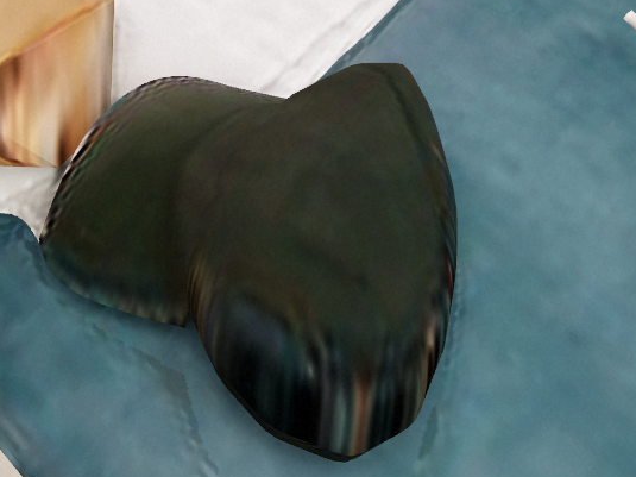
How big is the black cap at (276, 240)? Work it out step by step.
Actual span ≈ 17.6 cm
Opposite edges: (202, 343), (403, 65)
Span in pixels = sqrt((403 - 202)^2 + (343 - 65)^2) = 343 px
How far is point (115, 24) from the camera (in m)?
0.406
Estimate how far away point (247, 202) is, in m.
0.285
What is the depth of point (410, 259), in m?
0.281
